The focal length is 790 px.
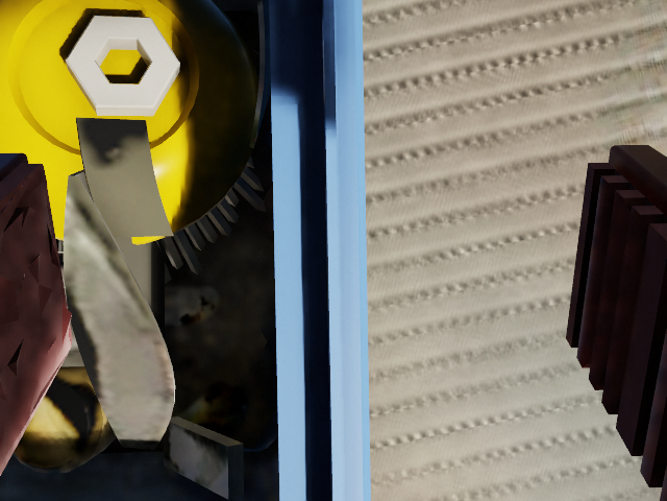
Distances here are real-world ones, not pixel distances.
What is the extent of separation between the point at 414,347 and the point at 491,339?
2.6 centimetres

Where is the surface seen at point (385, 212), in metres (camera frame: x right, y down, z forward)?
(0.017, -0.013, 0.263)

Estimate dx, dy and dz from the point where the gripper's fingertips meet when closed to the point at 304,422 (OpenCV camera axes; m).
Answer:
(-0.004, 0.031, 0.061)

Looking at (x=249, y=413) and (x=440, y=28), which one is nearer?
(x=249, y=413)

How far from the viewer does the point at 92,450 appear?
0.625 ft

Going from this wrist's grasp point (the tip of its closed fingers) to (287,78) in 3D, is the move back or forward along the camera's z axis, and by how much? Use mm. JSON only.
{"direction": "forward", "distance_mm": 59}

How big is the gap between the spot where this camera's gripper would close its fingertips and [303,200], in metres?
0.06

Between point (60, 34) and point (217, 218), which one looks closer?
point (60, 34)

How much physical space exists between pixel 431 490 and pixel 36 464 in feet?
0.43

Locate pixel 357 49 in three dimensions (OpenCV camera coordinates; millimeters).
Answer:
(5, -37, 147)

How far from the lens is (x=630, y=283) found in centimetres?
6.8

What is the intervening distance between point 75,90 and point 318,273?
7.8 centimetres

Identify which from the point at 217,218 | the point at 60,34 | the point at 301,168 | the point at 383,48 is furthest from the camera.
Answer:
the point at 383,48

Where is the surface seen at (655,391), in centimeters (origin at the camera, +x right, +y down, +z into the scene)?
(2.6, 1.1, 6.3)

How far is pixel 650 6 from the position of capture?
0.26 meters

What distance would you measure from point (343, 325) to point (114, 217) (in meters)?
0.05

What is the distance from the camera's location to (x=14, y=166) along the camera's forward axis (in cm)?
7.7

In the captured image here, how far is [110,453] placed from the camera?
226mm

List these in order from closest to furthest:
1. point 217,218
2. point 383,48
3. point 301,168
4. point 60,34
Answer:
point 301,168, point 60,34, point 217,218, point 383,48

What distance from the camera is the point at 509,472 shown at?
0.874 feet

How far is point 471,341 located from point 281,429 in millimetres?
132

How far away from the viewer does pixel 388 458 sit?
0.872 ft

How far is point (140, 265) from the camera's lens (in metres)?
0.20

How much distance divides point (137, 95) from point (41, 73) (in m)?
0.02

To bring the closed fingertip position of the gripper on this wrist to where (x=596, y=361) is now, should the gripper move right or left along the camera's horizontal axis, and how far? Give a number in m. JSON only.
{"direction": "right", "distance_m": 0.027}

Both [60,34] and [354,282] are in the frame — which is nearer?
[354,282]

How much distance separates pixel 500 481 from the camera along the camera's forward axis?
0.875 feet
